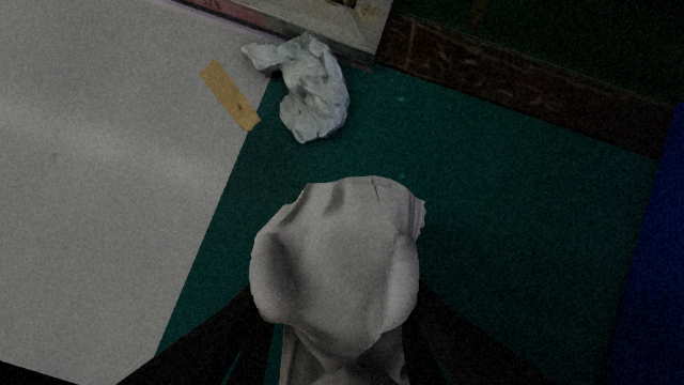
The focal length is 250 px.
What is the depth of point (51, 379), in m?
0.426
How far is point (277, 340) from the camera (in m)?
0.193
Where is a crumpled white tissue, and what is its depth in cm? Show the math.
Pixel: (327, 103)
Edges: (280, 45), (336, 130)
Span in the image = √((336 − 280)² + (130 − 45)²) = 102 px
Actual span ≈ 7.8 cm
Depth = focal length × actual span ÷ span in the image = 250 × 7.8 ÷ 102 = 19.1 cm
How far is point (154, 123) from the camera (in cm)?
19.9
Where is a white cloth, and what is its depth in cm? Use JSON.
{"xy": [298, 267], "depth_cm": 8.7}
